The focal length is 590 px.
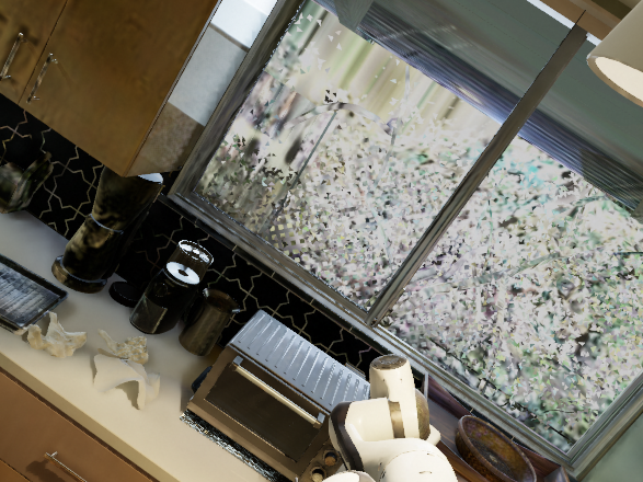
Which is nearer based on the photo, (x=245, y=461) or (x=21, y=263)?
(x=245, y=461)

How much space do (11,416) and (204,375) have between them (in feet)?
1.649

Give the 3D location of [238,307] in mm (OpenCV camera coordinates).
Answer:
(-268, 214, 1902)

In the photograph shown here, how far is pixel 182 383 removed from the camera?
5.578ft

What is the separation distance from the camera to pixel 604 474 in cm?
177.0

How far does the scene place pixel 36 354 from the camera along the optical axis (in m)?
1.464

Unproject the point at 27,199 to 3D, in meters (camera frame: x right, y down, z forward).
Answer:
(-0.979, -0.137, 1.979)

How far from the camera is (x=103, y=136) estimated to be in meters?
1.551

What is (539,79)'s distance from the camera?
1.741m

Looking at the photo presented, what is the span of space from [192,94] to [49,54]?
36.3 cm

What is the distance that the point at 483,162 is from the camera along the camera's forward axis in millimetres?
1809

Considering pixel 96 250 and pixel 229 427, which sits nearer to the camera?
pixel 229 427

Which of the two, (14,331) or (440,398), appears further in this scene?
(440,398)

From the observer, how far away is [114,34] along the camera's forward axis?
4.920 feet

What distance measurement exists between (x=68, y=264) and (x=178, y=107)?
0.598 m

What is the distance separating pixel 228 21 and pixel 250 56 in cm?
29.6

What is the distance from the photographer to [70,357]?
1525 mm
